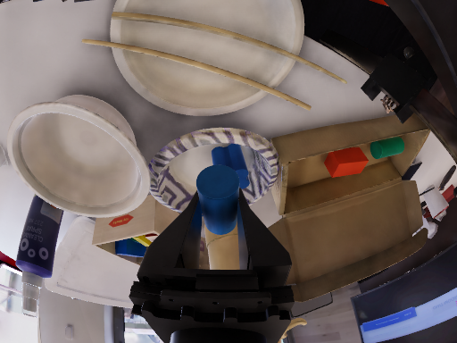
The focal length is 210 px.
[INFO] the white bowl near 70,158 observed depth: 202 mm
[INFO] required lateral move for the white bowl near 70,158: left
[INFO] the chopstick near 157,54 side relative to gripper (left/right): left
